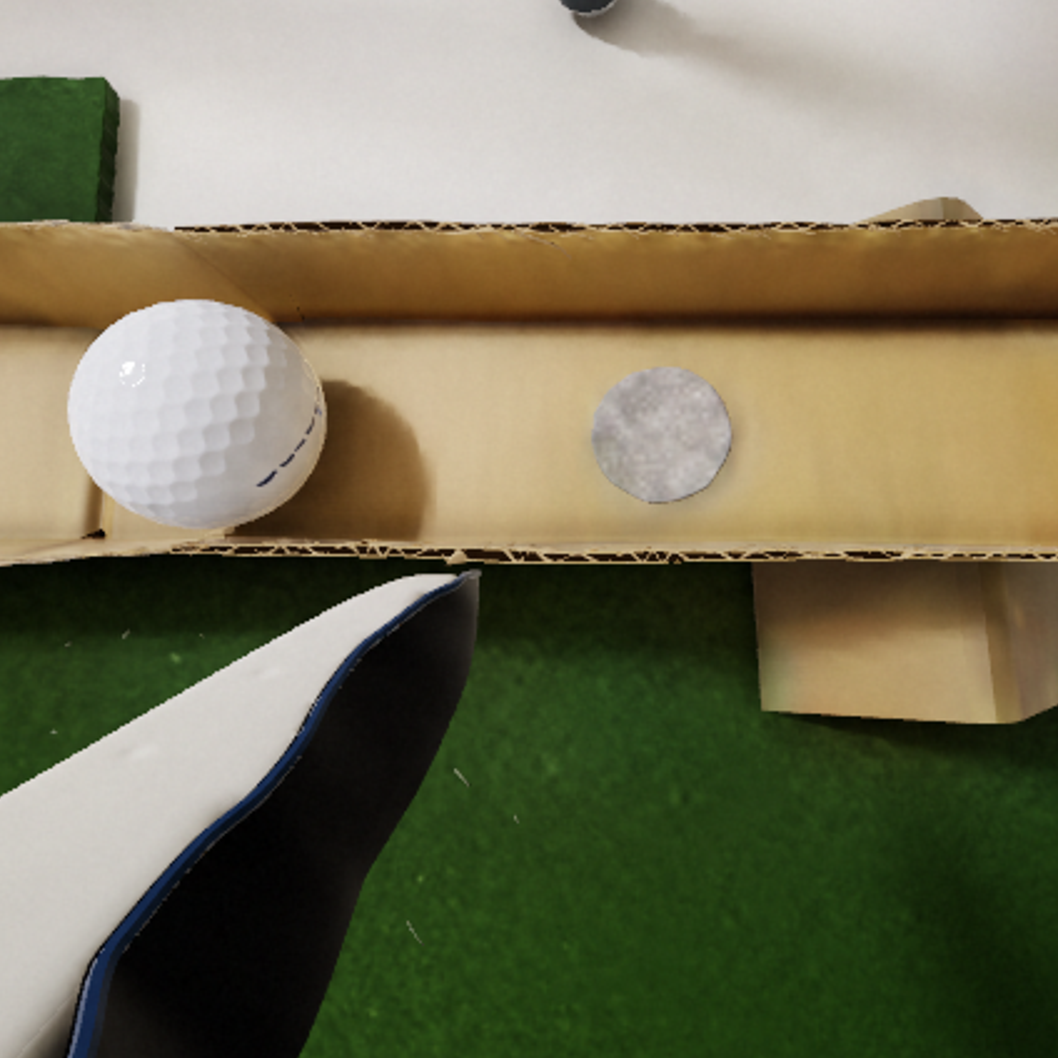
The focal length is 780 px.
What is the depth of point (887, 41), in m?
0.218
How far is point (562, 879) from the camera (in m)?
0.168
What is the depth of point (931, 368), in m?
0.153
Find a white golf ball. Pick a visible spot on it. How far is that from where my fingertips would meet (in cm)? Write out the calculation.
Where the fingertips would meet: pixel (620, 601), depth ≈ 8.1 cm
White golf ball: pixel (165, 422), depth ≈ 12.7 cm
Forward = object depth - fingertip depth = 12.7 - 8.1 = 4.6 cm
Right of the fingertips ≈ -7.3 cm
Down from the fingertips ≈ -2.2 cm
Straight-line distance = √(forward² + right² + down²) = √(4.6² + (-7.3)² + (-2.2)²) = 8.9 cm
